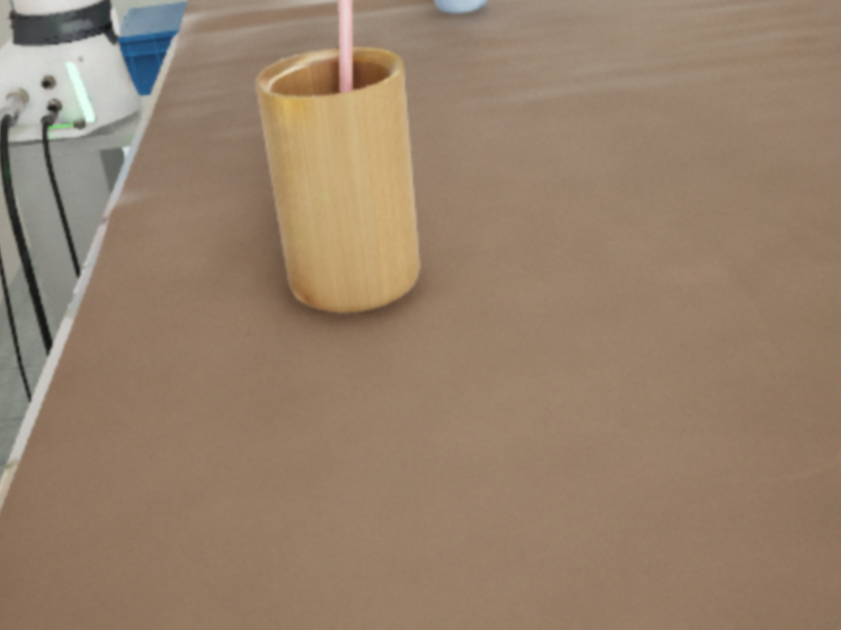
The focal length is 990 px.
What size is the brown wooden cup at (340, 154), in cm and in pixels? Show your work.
Actual size ≈ 15.0 cm
Edge pixels: (325, 48), (362, 309)
Size in pixels = √((362 - 325)² + (309 - 48)²) = 264 px
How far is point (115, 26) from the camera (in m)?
1.211
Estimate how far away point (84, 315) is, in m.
0.596
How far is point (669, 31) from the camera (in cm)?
94.4
